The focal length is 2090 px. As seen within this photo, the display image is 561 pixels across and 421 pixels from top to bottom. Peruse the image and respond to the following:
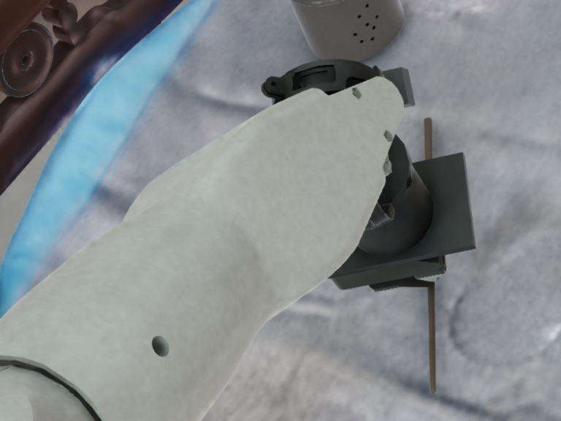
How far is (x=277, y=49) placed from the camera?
1.626 m

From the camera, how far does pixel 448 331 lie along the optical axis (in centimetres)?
137.8

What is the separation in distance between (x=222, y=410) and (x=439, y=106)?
0.289 metres

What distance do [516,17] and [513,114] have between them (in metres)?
0.101

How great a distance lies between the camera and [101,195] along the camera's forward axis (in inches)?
62.24

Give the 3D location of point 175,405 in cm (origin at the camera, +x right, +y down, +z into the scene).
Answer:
(-4.9, 9.1, 98.0)

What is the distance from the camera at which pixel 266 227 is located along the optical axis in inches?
42.28

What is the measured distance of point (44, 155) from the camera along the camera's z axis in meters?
2.568

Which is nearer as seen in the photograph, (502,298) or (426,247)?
(426,247)

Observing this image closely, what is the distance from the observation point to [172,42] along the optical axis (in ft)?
5.497

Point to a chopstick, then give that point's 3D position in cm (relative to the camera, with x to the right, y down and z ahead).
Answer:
(433, 384), at (9.8, 11.1, 133.3)

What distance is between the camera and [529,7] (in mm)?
1562

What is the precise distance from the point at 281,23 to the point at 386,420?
41.9cm

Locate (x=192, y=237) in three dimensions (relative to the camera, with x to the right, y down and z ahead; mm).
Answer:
(-44, 13, 1037)

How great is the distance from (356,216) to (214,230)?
0.105 meters

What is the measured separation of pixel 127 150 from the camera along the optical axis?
5.268ft

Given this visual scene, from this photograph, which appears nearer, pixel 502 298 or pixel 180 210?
pixel 180 210

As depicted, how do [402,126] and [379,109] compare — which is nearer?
[379,109]
